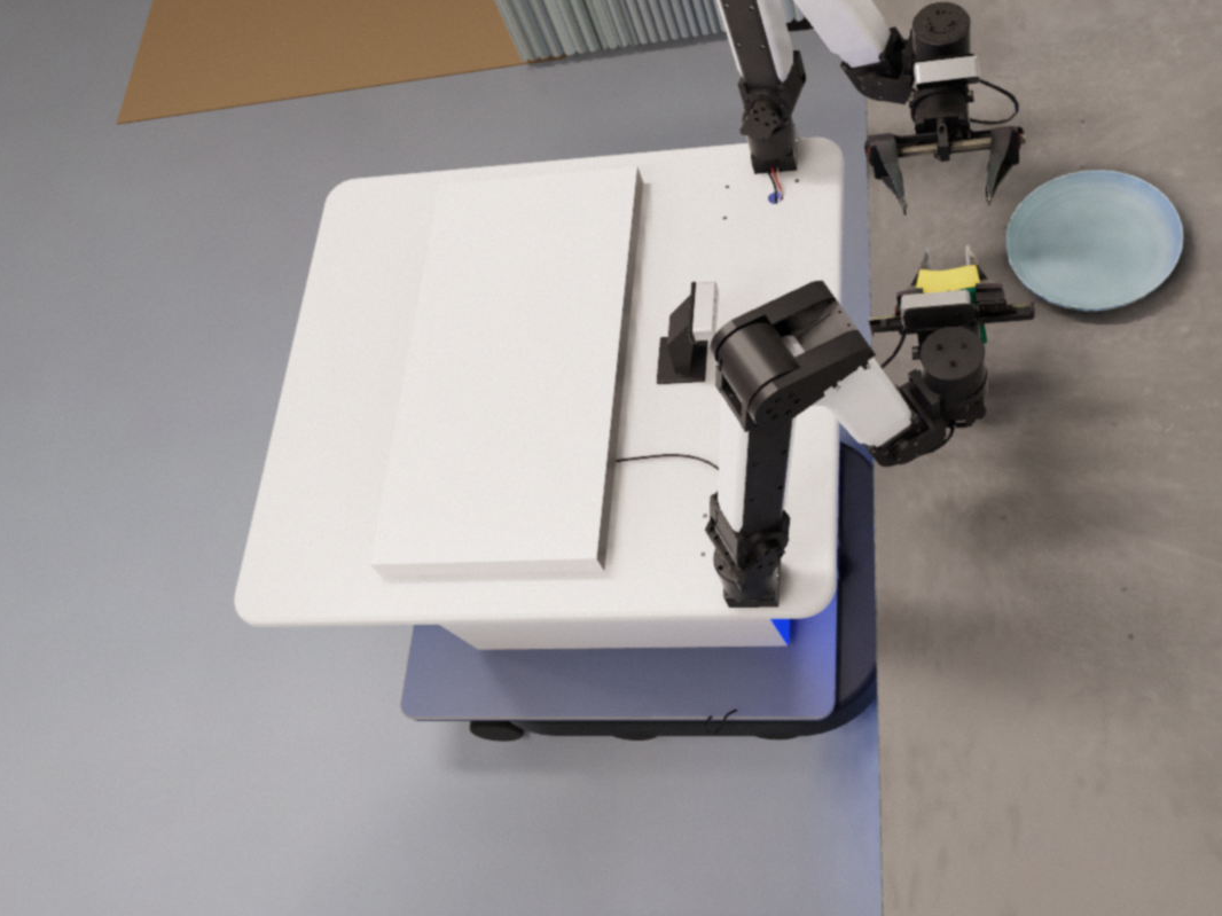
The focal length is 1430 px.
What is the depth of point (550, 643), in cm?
222.9
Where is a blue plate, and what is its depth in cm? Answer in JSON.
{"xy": [1074, 243], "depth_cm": 168.1}
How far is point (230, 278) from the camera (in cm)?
303.3
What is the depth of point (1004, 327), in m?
1.66
